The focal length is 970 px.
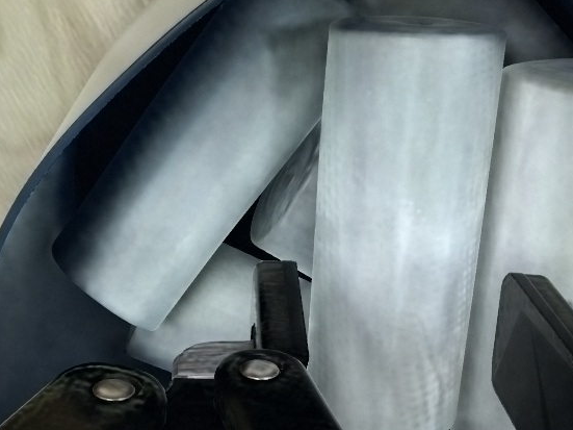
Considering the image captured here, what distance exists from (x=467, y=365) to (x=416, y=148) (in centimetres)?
5.2

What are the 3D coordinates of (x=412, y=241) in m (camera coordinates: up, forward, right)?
(-0.005, 0.180, 0.023)

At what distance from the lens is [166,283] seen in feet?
0.657

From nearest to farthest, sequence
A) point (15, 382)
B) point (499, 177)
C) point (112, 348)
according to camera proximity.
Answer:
point (15, 382) → point (499, 177) → point (112, 348)

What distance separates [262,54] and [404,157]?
0.132 feet

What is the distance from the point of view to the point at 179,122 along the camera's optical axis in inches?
7.77

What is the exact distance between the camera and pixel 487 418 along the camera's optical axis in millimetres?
199

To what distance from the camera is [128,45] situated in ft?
0.557

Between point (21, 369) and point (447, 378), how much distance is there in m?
0.081

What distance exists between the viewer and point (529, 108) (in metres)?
0.181

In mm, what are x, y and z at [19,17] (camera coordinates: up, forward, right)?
(47, 226, -64)

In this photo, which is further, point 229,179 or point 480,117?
point 229,179

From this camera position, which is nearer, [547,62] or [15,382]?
[15,382]

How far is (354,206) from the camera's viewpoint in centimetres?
18.2

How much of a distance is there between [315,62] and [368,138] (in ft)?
0.094

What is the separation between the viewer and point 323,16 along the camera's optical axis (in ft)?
0.648

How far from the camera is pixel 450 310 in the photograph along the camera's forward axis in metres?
0.188
